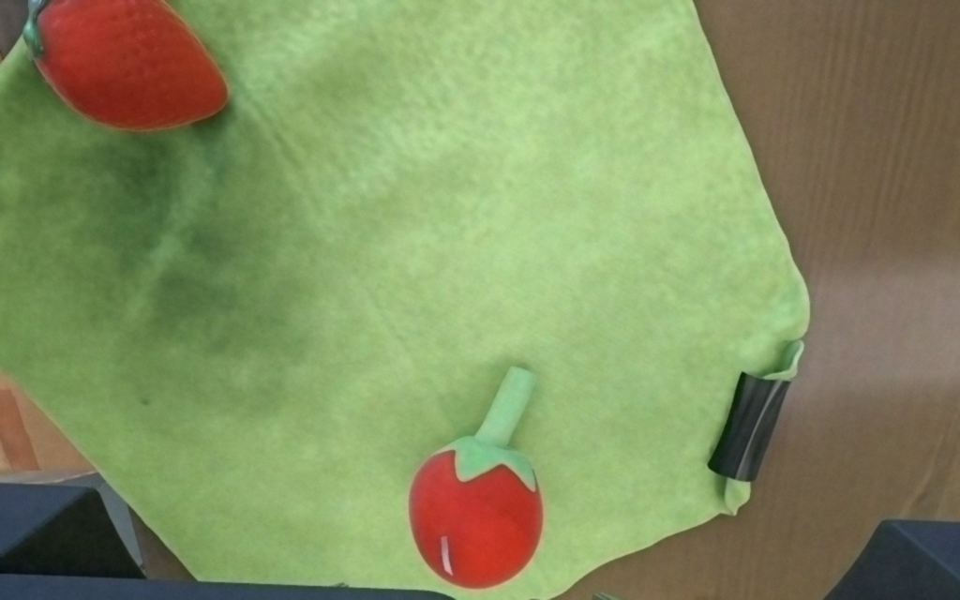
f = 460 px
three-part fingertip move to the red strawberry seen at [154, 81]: left: 9 cm, up: 15 cm, forward: 3 cm
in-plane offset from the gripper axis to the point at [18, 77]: left: 15 cm, up: 15 cm
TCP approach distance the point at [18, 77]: 5 cm
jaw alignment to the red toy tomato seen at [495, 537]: right: 1 cm, up: 1 cm
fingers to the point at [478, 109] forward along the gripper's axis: 6 cm
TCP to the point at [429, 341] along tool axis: 6 cm
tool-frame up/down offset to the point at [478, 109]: up: 14 cm
